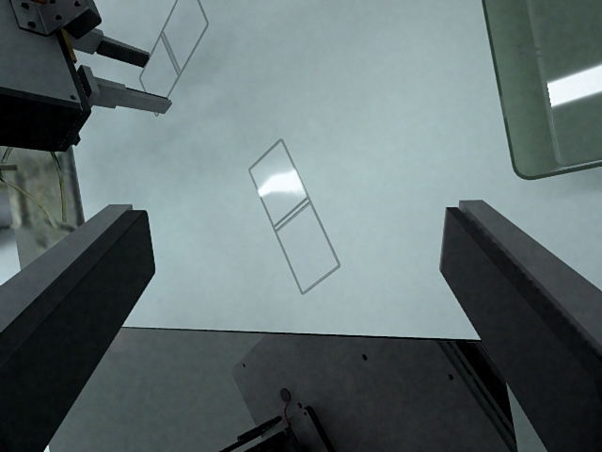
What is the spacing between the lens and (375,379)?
0.78 m

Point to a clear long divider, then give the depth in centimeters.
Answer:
[181,40], 37.8 centimeters

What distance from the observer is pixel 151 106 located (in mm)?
392

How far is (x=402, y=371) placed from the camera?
2.438 feet

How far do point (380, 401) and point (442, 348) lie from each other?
0.16m

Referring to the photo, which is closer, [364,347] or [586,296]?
[586,296]

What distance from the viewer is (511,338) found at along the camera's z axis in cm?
5.6

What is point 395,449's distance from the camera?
769mm

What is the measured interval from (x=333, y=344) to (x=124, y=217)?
2.634ft

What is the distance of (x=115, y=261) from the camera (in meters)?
0.07

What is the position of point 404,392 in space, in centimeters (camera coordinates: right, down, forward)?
(16.5, 26.3, 74.3)

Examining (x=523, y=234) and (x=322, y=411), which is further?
(x=322, y=411)

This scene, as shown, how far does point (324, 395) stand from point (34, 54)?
29.51 inches

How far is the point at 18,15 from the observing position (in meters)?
0.31

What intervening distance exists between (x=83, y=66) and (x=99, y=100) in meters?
0.03

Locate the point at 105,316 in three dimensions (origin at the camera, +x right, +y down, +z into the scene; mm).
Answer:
(-27, 12, 64)

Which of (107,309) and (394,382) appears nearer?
(107,309)

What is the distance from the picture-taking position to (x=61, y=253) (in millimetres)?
63
